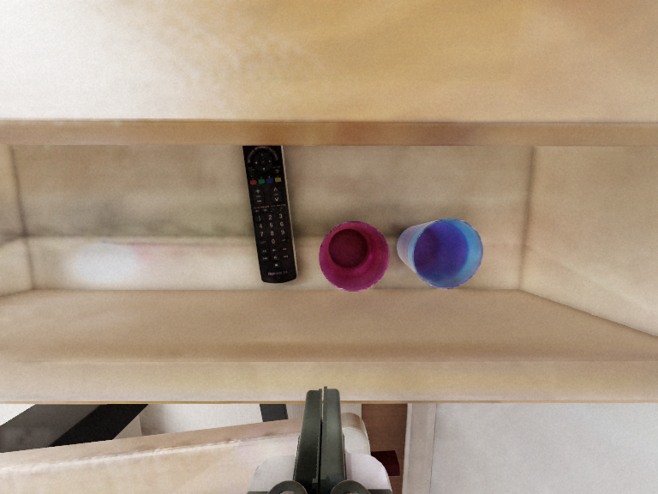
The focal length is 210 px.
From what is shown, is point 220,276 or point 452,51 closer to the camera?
point 452,51

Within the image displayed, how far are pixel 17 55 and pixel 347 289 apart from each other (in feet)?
0.751

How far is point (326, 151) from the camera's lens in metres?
0.288

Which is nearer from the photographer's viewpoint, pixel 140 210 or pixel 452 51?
pixel 452 51

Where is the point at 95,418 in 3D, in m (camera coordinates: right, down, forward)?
(-0.254, 0.186, 0.226)

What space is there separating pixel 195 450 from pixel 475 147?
1.366ft

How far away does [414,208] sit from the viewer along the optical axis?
0.297 m

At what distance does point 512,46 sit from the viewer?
0.070 meters

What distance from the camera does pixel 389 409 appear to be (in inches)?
36.93

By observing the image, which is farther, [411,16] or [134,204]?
[134,204]

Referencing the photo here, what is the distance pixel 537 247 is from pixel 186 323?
1.443 ft

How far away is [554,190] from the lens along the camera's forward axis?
0.861 feet

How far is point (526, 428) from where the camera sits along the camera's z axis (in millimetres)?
391

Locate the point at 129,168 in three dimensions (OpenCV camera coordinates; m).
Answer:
(-0.279, -0.110, 0.290)

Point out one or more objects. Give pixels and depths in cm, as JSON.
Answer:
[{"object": "blue cup", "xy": [433, 245], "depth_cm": 30.0}, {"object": "magenta cup", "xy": [342, 249], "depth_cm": 30.1}]

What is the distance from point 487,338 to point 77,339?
1.153 ft

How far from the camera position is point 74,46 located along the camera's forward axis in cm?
7.0

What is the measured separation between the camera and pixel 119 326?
0.200m
